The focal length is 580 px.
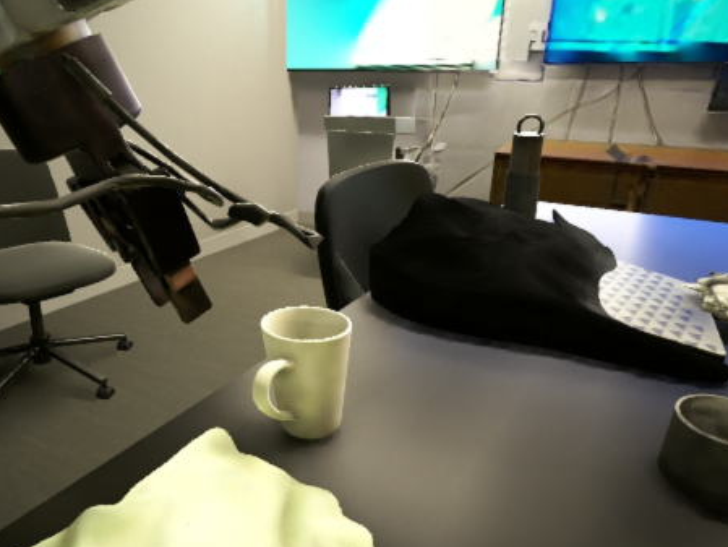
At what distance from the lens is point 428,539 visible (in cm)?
45.0

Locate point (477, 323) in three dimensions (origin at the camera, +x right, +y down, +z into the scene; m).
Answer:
(0.151, 0.068, 0.800)

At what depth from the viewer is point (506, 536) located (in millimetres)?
461

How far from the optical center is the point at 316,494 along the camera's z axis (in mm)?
452

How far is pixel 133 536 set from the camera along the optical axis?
15.41 inches

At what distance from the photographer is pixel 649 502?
1.681 feet

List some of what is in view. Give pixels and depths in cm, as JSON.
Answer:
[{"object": "mug", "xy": [315, 351], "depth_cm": 51.1}, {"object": "black jacket", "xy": [448, 249], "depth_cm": 88.0}]

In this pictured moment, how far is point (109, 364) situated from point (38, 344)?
263 mm

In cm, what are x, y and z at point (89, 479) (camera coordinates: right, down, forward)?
(-23.8, 17.9, 48.2)

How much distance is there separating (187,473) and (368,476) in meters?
0.158

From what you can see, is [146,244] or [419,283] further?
[419,283]

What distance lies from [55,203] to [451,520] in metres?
0.393

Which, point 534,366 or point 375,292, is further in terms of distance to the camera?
point 375,292

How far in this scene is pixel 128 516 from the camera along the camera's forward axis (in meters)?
0.402

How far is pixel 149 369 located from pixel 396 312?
4.982 ft

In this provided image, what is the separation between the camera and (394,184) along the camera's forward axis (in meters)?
1.235

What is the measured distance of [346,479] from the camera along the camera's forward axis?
0.509 m
